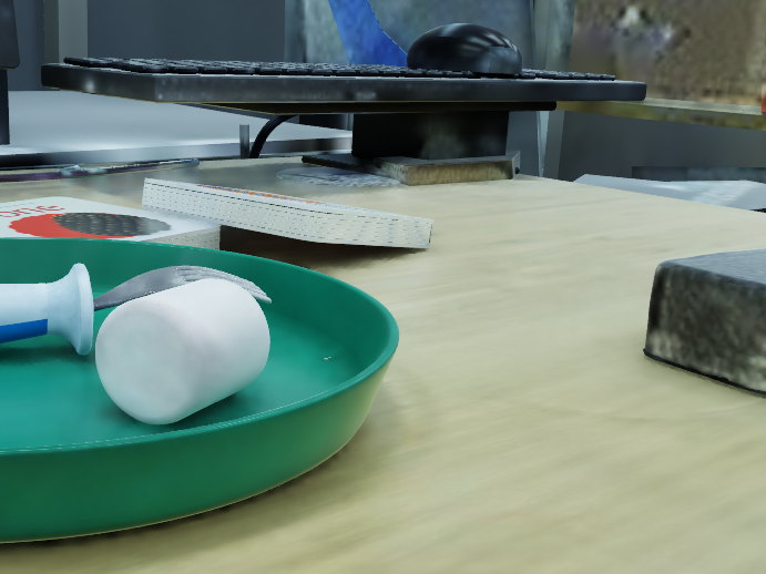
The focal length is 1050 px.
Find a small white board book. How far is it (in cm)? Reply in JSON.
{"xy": [332, 229], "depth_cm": 40.9}
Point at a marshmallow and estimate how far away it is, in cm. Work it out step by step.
Position in the image: (206, 330)
Edge pixels: (99, 378), (267, 323)
Size in the image = sqrt((267 - 99)^2 + (378 - 323)^2) = 177 px
Actual size ≈ 4.0 cm
Depth = focal length * actual size / size in the image = 1050 * 4.0 / 177 = 23.7 cm
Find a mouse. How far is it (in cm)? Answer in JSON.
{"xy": [442, 52], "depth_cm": 71.1}
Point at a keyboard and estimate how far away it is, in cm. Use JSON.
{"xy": [408, 84], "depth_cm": 64.2}
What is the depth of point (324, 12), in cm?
114.5
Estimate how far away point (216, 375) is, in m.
0.23
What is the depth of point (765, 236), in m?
0.55
